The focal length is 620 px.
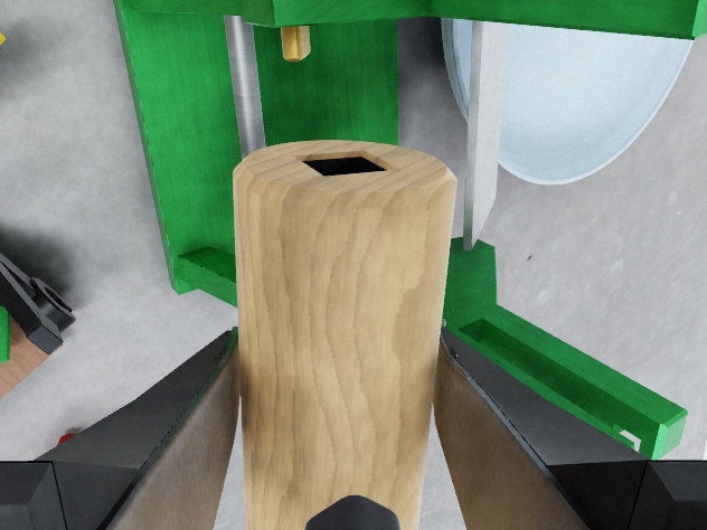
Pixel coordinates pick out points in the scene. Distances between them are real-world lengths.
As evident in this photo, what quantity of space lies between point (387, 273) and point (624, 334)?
0.475 metres

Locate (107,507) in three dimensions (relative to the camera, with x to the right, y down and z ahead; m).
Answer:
(-0.028, 0.028, 0.070)

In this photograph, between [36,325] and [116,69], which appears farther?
[116,69]

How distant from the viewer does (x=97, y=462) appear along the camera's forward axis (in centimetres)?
8.0

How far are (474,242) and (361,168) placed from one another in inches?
5.32

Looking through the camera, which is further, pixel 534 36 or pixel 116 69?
pixel 534 36

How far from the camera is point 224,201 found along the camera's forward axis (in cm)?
25.1

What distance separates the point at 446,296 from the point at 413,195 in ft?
0.388

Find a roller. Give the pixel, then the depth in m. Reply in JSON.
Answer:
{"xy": [379, 262], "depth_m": 0.097}

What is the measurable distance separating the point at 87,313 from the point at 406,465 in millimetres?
174

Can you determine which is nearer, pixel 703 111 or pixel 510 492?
pixel 510 492

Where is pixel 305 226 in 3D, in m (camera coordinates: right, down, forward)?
(-0.007, -0.006, 0.095)

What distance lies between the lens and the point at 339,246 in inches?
3.75

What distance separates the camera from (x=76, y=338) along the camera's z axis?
24.8cm

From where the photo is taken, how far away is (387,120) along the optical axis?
0.283m

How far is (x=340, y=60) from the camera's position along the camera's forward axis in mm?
258

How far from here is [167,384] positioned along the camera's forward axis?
0.103 metres

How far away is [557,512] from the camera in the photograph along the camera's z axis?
77 millimetres
